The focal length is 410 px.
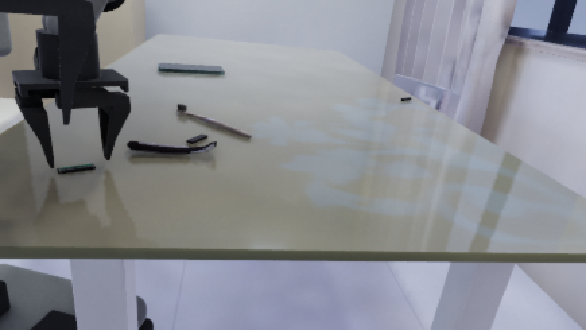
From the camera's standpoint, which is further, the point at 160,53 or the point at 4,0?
the point at 160,53

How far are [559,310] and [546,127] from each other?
704 mm

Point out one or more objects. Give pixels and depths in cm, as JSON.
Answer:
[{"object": "razor handle", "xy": [173, 148], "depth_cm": 55.4}, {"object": "black phone", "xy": [214, 70], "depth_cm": 109.7}, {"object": "toothbrush", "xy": [233, 129], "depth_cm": 66.5}]

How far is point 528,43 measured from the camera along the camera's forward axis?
1.77 meters

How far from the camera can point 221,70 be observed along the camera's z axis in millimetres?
1107

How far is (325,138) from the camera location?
0.70 meters

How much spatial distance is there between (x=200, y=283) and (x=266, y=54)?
864 mm

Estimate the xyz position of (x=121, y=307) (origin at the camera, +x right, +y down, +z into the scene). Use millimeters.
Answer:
(-212, 177, 516)

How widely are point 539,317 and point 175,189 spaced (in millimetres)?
1525

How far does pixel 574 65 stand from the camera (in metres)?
1.53

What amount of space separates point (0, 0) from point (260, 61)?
3.901 feet

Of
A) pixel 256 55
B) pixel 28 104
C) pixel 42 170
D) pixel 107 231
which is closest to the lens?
pixel 107 231

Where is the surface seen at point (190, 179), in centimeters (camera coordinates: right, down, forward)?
(-12.2, 1.8, 49.6)

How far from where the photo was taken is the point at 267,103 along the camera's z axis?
0.88 m

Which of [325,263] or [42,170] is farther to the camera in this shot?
[325,263]

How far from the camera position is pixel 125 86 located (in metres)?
0.46

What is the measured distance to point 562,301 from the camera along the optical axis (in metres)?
1.53

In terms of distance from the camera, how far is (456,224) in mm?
463
